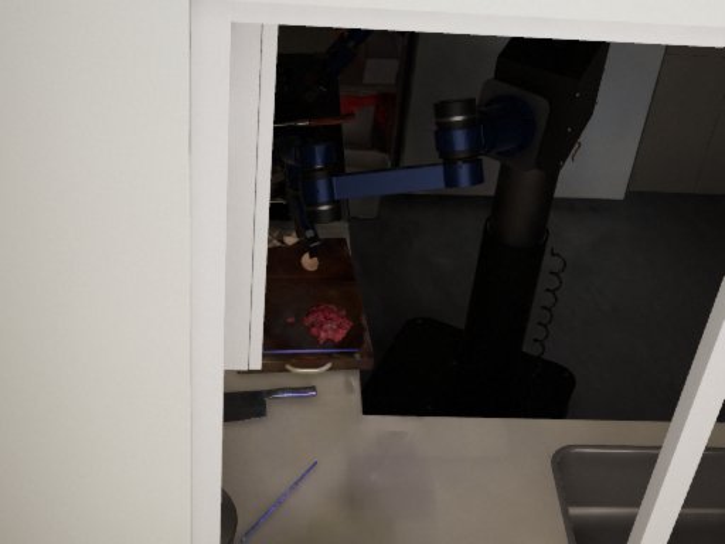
Depth of the spot at pixel (623,125) from the viewer? Use m. 4.56
Which is farther from the spot the photo was taken from, the steel cleaver near (232,407) or the spot at pixel (163,40)? steel cleaver near (232,407)
Guess how far the spot at pixel (96,145) is from the lens. Use m. 1.26
Please tell me the depth of the spot at pixel (581,99) as seen from the camera. Use m. 2.65
I want to know how far the spot at pixel (596,157) is from the camera. Use m. 4.65
Which is farther out, the spot at pixel (598,483) or the spot at pixel (104,200)? spot at pixel (598,483)
Estimate, in the real 3D scene, the distance from the spot at pixel (163,40) to the steel cleaver near (232,407). Use m. 1.63
